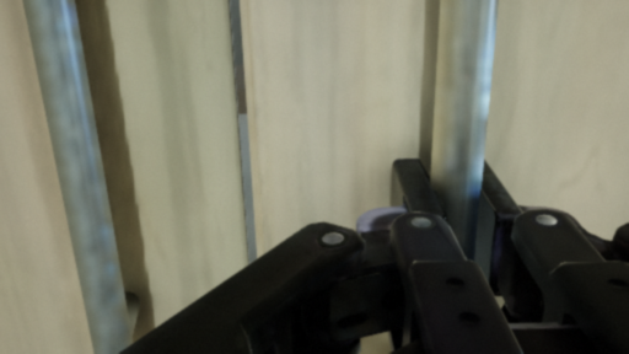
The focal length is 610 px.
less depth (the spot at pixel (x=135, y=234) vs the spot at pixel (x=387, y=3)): The spot at pixel (x=387, y=3)
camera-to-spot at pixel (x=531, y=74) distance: 6.7 inches
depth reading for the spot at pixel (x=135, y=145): 7.7 inches
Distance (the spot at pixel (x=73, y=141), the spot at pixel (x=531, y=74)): 4.9 inches
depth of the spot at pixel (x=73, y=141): 6.3 inches
